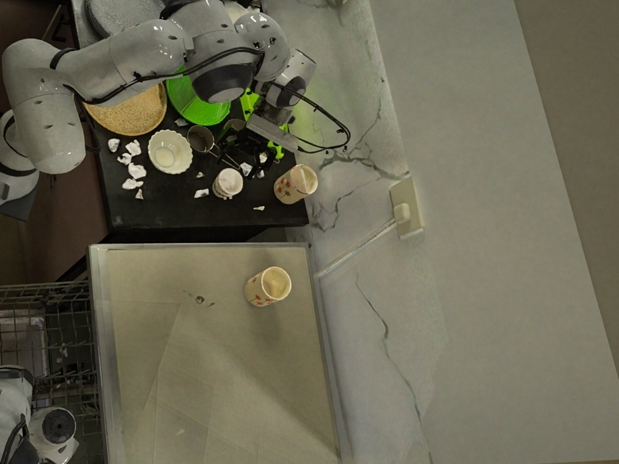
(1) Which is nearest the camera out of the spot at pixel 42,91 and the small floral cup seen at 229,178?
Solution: The spot at pixel 42,91.
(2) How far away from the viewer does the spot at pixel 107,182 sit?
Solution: 6.0 ft.
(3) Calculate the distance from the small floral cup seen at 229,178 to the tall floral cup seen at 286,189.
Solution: 0.5 ft.
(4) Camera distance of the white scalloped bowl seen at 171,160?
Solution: 6.3 ft.
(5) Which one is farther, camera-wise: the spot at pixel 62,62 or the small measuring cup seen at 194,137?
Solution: The small measuring cup seen at 194,137.
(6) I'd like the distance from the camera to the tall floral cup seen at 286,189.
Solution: 6.6 ft.
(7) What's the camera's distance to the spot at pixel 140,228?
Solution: 6.0 ft.
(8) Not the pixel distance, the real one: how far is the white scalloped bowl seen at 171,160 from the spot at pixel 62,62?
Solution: 1.9 ft.
